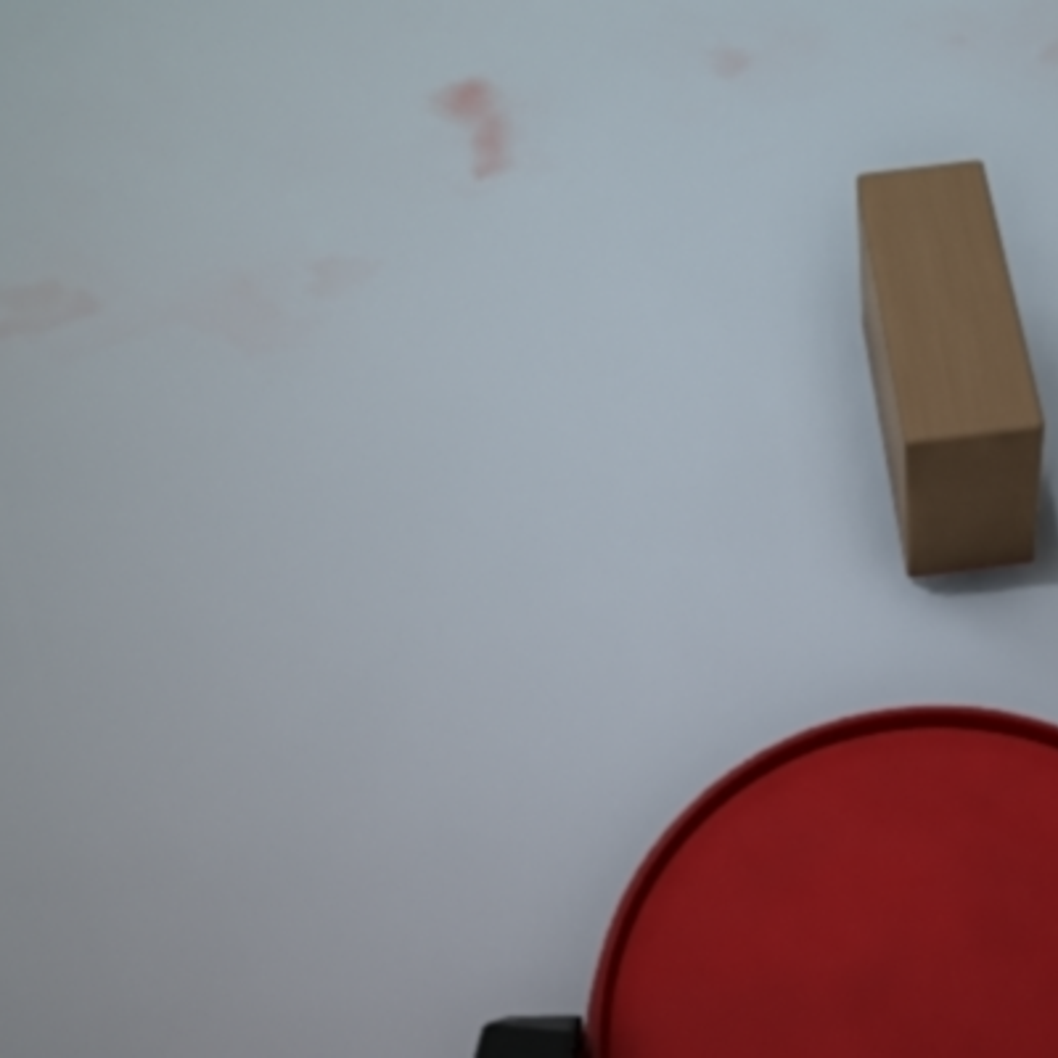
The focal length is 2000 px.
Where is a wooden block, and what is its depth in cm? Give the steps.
Position in the image: (942, 363)
Edge pixels: (916, 167), (987, 568)
Size in the image = sqrt((987 - 916)^2 + (568 - 167)^2) = 407 px
Actual size ≈ 5.3 cm
Depth = focal length * actual size / size in the image = 2000 * 5.3 / 407 = 26.0 cm
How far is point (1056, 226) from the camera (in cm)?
29.4
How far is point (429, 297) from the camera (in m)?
0.291
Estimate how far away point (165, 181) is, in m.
0.306
